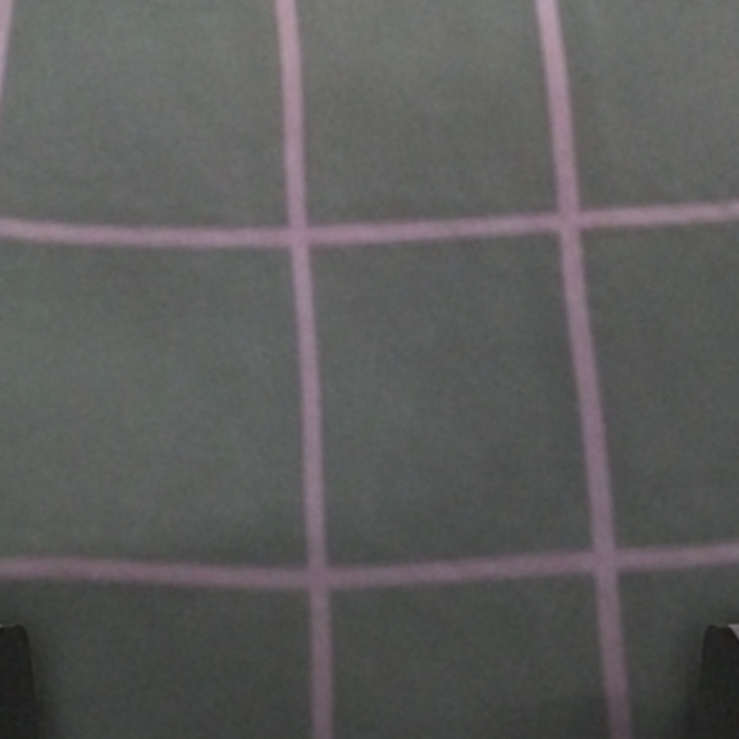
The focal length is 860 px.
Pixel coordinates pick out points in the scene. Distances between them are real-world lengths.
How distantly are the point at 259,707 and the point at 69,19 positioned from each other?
106 millimetres

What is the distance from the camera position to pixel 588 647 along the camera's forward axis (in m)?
0.120

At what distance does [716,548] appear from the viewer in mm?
121

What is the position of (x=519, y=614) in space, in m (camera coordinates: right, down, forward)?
(0.021, 0.034, 0.121)

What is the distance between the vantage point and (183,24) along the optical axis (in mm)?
132

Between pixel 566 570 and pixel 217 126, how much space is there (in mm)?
83

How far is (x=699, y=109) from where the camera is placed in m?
0.128

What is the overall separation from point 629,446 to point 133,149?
0.281 ft

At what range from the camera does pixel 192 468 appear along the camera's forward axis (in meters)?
0.124

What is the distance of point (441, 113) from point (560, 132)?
0.018 m

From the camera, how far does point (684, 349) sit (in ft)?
0.407

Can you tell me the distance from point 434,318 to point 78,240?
0.054 metres

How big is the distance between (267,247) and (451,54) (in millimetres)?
41

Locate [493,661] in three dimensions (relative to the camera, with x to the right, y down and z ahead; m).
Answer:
(0.017, 0.040, 0.120)

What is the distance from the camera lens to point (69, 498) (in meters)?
0.124

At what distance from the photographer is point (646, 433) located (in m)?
0.123

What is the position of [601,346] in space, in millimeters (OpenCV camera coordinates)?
(34, -3, 124)

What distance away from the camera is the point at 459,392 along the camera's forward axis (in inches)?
4.90
